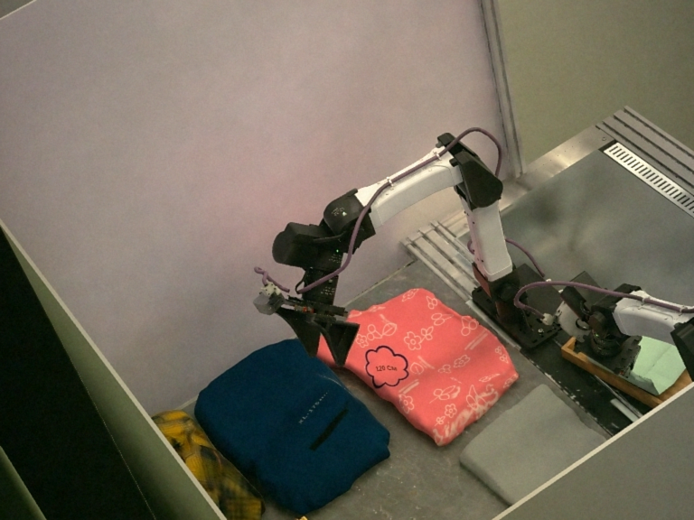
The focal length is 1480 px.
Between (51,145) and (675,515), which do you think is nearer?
(675,515)

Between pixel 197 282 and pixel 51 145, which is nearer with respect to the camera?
pixel 51 145

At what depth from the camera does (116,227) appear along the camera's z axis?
8.752 ft

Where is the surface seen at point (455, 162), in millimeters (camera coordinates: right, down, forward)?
(187, -167, 2538)

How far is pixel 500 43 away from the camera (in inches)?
115.73

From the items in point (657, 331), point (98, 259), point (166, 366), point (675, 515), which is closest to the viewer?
point (675, 515)

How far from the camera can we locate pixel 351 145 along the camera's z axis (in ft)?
9.498

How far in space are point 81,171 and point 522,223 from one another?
97.1 centimetres

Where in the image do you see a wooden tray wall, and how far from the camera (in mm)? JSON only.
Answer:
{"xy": [567, 353], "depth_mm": 2775}

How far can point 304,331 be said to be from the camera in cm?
262.6

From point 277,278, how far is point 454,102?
19.90 inches

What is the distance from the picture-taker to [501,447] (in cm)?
265.8

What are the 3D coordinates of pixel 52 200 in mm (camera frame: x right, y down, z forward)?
(-509, -102, 2558)

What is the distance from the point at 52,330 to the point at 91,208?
160.6 cm

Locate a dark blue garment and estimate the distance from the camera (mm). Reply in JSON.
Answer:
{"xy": [276, 443], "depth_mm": 2711}

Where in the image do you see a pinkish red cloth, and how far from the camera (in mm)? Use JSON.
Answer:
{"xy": [445, 366], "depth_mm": 2820}

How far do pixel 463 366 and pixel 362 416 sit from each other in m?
0.219

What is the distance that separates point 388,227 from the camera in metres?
3.082

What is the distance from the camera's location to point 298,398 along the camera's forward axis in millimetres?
2766

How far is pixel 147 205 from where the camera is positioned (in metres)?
2.683
